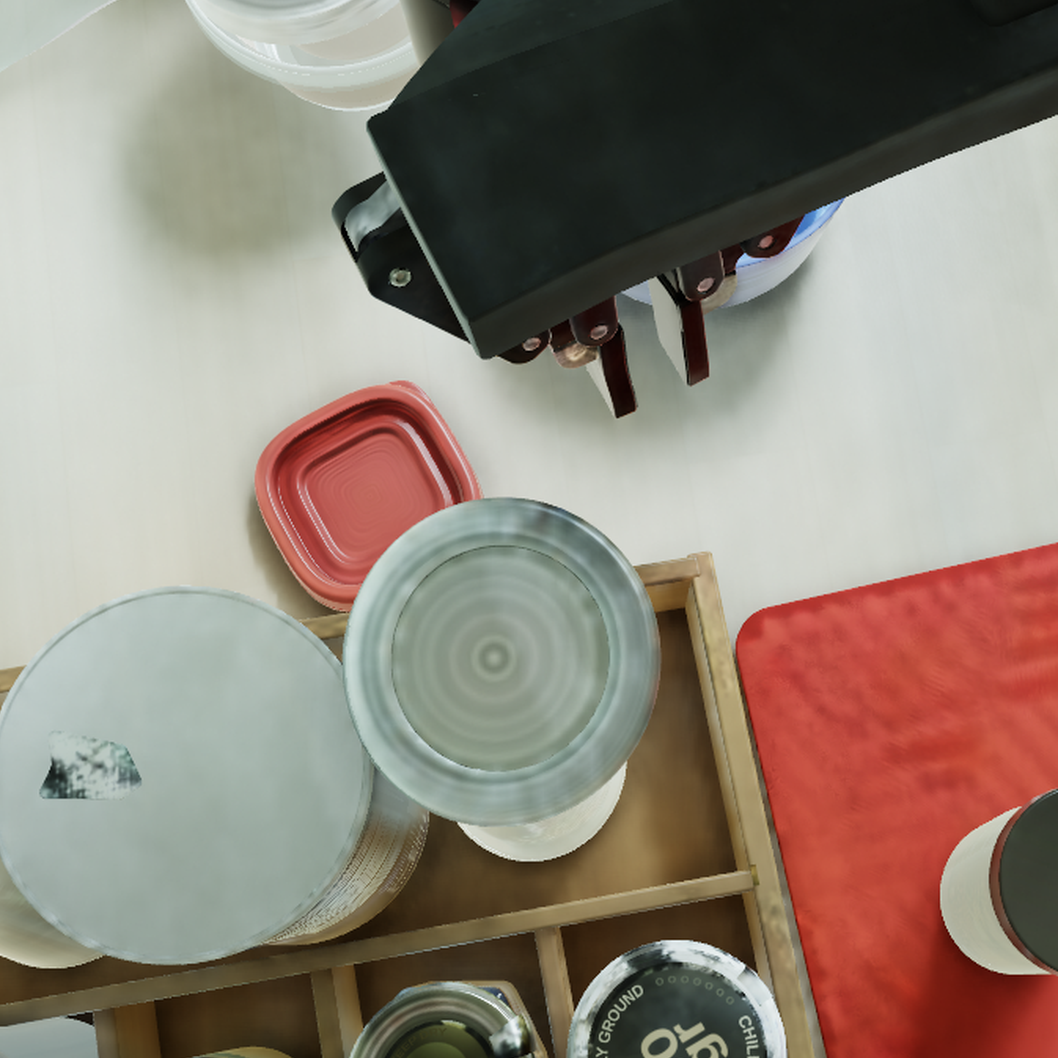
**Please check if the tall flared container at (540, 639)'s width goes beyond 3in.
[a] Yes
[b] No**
b

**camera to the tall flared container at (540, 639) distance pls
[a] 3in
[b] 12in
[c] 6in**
b

